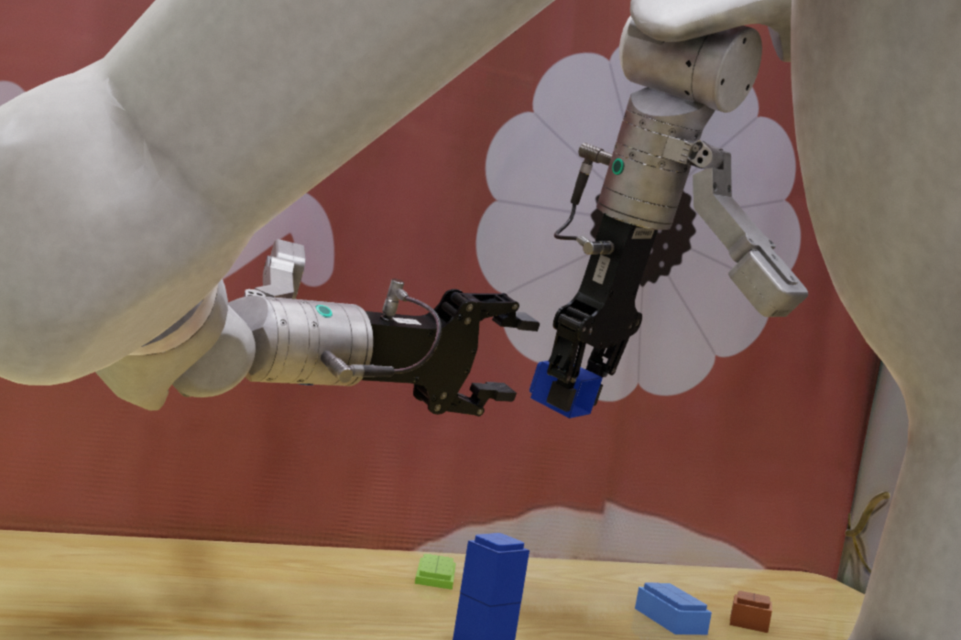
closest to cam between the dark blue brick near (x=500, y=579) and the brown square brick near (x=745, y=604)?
dark blue brick
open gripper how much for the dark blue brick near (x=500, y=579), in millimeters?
44
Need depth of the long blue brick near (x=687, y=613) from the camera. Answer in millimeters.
1022
